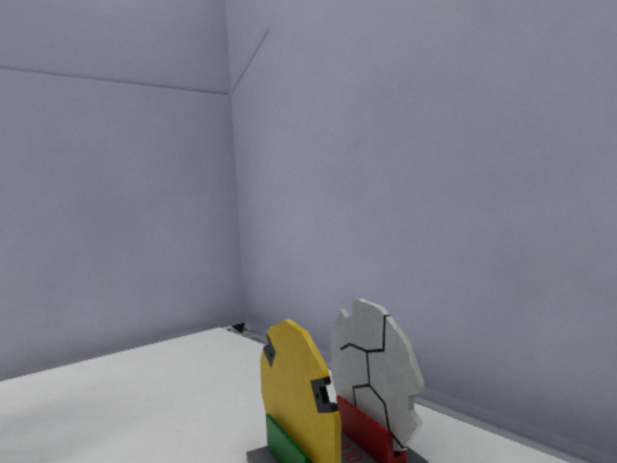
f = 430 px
Input: Which is farther from the spot the photo was taken from, the yellow disc near column 299, row 391 or the point at column 285, row 193?
[A] the point at column 285, row 193
[B] the yellow disc near column 299, row 391
Output: [A]
Input: is the point at column 465, row 443 further away than 19 centimeters from cam
[A] Yes
[B] No
Output: [A]
Input: Estimate the distance that separates the point at column 555, row 126 and the yellow disc near column 299, row 391.
[A] 51.7 centimeters
[B] 30.9 centimeters
Output: [B]
